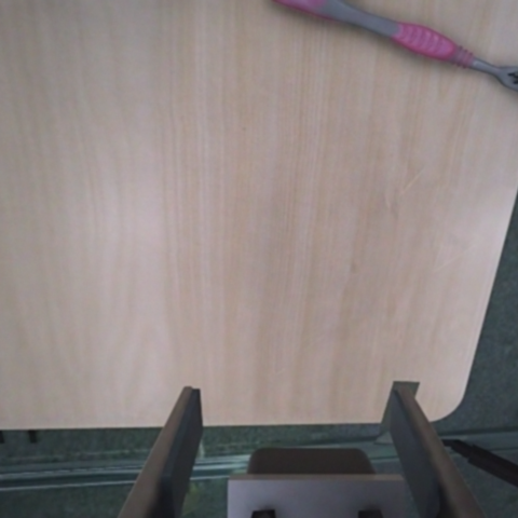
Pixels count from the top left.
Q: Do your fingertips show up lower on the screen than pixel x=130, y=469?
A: No
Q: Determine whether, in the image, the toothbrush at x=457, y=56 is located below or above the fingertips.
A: Above
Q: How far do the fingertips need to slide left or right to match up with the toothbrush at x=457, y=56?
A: Right 92 mm
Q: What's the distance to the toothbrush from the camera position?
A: About 214 mm
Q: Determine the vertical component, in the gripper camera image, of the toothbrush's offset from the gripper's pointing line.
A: Up 151 mm
